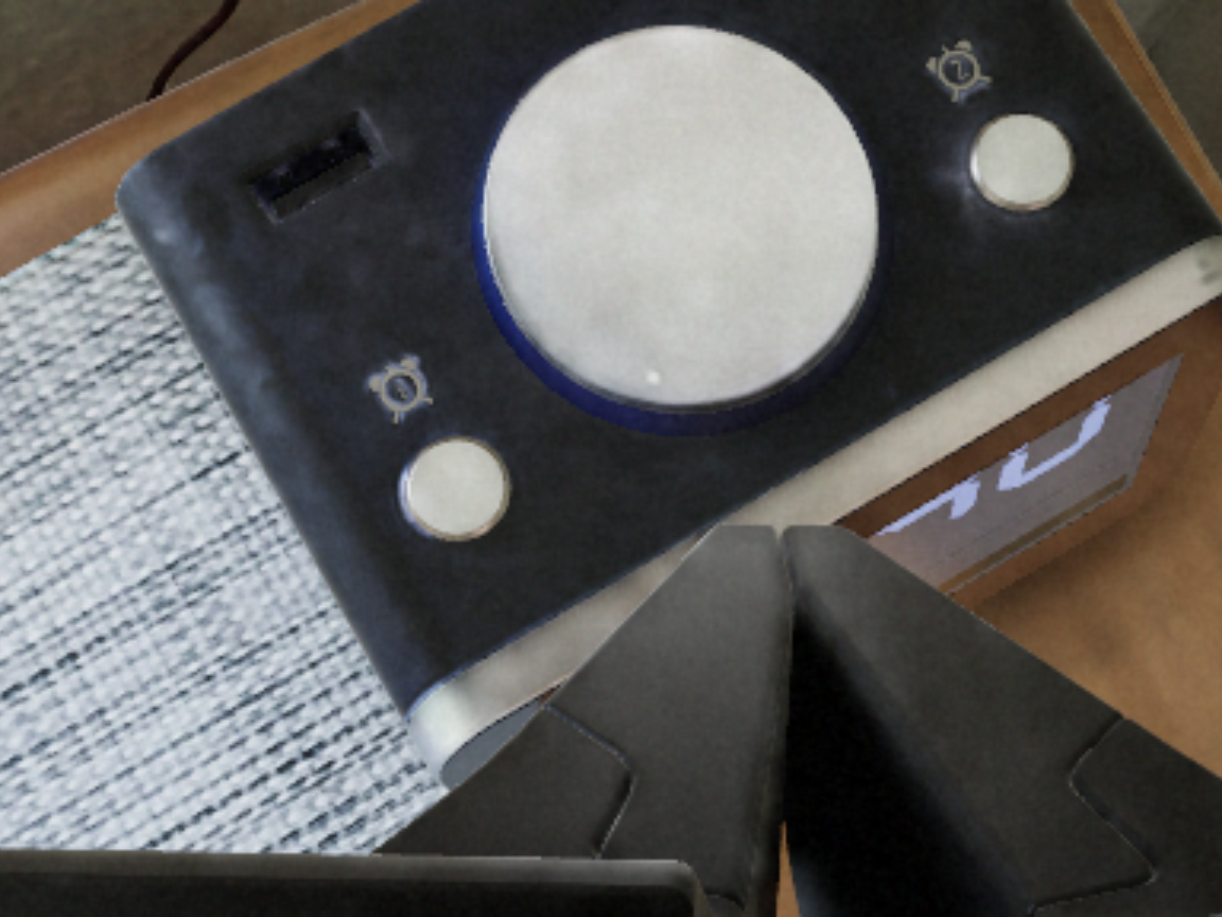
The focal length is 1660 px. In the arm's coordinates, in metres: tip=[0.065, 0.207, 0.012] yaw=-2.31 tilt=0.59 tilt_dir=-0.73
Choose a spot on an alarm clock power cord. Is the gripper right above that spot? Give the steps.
Alarm clock power cord: at (176, 58)
Where the gripper would land: (722, 661)
Offset right in the picture: about -0.091 m
Offset up in the picture: about 0.107 m
Picture right, in the arm's axes = (cos(yaw), sin(yaw)) = (cos(-2.31), sin(-2.31)) = (-0.674, -0.739)
Picture up, in the arm's axes = (-sin(yaw), cos(yaw)) = (0.739, -0.674)
Move = offset right * picture right + offset up * picture up = -0.091 * (-0.674, -0.739) + 0.107 * (0.739, -0.674) = (0.140, -0.005) m
Goal = tip + move = (0.065, 0.207) + (0.140, -0.005) = (0.205, 0.202) m
Distance to move = sqrt(0.140^2 + (-0.005)^2) = 0.140 m
Lined up (within 0.02 m)? 0.140 >= 0.02, so no
